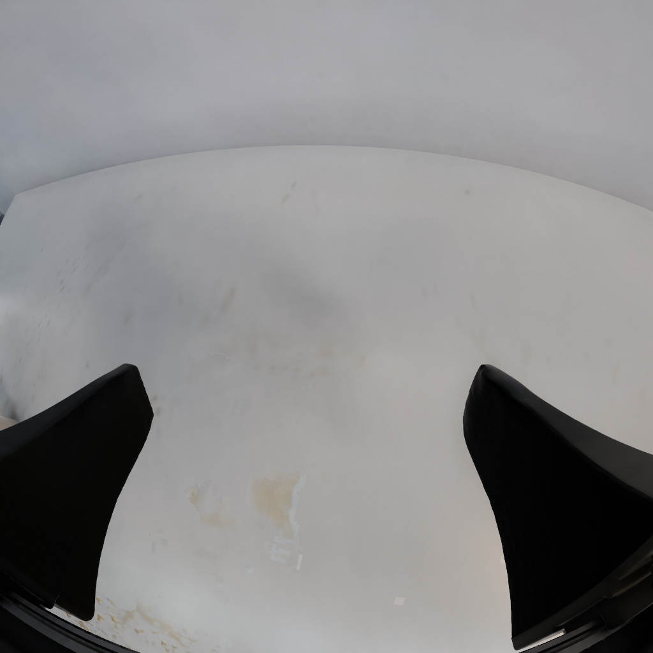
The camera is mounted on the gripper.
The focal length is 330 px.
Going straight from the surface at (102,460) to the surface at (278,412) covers 10.1 centimetres.
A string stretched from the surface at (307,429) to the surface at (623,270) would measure 22.1 centimetres.
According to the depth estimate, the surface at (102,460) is 6.7 centimetres from the camera.
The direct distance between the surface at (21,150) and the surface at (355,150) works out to 37.4 centimetres.
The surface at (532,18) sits 8.3 centimetres from the camera.
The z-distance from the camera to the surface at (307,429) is 15.7 centimetres.
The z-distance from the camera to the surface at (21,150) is 21.8 centimetres.
